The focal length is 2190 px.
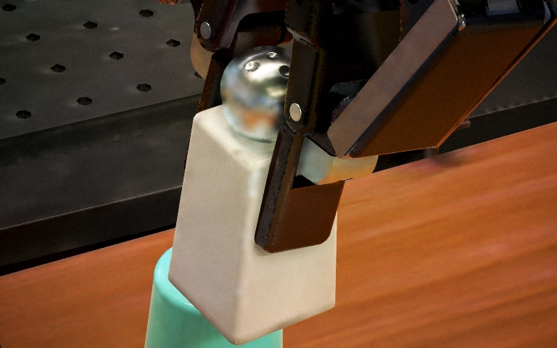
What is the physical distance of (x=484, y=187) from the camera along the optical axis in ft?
2.706

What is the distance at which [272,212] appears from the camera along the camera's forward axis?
563mm

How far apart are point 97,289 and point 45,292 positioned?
0.018 metres

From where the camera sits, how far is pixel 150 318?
0.665 metres

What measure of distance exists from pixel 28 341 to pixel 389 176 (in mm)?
166

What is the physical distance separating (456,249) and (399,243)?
2.1cm

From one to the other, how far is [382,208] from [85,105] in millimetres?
127

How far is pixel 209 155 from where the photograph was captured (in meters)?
0.573

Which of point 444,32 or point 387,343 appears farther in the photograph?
point 387,343

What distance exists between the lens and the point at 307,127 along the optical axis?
544 millimetres

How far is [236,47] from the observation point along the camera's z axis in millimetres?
575

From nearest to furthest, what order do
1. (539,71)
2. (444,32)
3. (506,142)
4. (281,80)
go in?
(444,32) → (281,80) → (506,142) → (539,71)

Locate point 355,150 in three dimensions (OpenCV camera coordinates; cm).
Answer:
(1.8, -0.6, 52.9)

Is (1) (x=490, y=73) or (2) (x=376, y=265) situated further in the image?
(2) (x=376, y=265)

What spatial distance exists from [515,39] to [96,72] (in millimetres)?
379

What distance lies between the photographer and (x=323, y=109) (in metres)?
0.543

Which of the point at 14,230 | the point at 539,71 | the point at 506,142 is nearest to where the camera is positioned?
the point at 14,230

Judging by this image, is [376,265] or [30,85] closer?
[376,265]

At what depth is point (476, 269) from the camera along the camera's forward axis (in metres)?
0.783

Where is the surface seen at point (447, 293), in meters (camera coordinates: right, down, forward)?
(0.060, 0.042, 0.770)

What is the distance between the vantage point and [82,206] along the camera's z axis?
2.654 ft

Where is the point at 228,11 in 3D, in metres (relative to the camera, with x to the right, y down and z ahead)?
(-0.013, -0.042, 0.564)

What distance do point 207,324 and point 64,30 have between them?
0.270m
